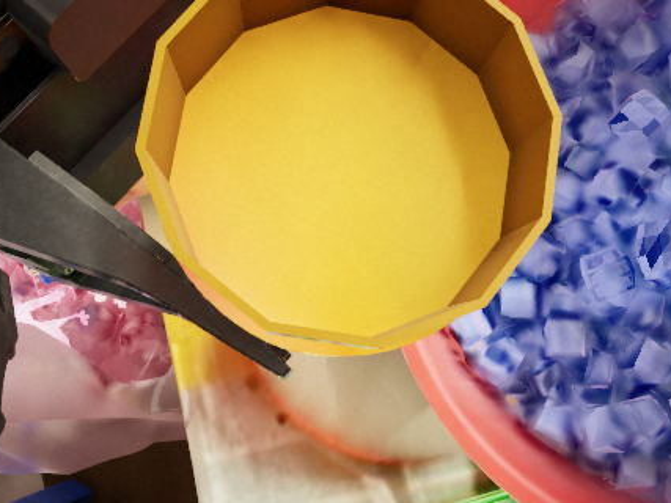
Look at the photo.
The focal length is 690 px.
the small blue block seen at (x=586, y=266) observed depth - 24.9 cm
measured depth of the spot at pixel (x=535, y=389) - 26.2 cm
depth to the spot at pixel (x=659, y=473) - 23.5 cm
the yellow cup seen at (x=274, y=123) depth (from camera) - 12.3 cm
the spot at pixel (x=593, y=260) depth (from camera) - 25.2 cm
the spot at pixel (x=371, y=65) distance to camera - 12.6 cm
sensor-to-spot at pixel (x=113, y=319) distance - 64.3 cm
